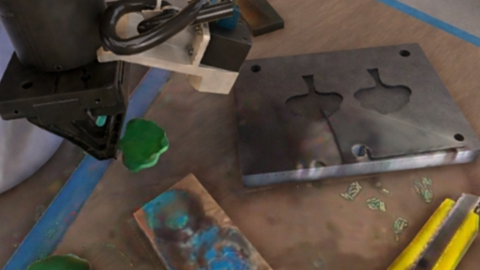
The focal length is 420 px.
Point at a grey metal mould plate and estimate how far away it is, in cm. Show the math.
Position in the image: (346, 96)
Edges: (236, 124), (454, 100)
Size in the image = sqrt((454 - 236)^2 + (124 - 100)^2) = 219 px
True size ≈ 20.0 cm
Distance from the camera = focal length * true size / size in the image = 420 * 20.0 / 219 = 38.4 cm
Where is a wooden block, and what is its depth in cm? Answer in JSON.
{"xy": [203, 228], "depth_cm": 29.7}
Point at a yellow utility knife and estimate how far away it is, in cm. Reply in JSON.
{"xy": [435, 261], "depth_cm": 28.3}
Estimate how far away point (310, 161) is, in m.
0.34
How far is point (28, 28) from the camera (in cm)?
21.9
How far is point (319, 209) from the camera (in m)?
0.33
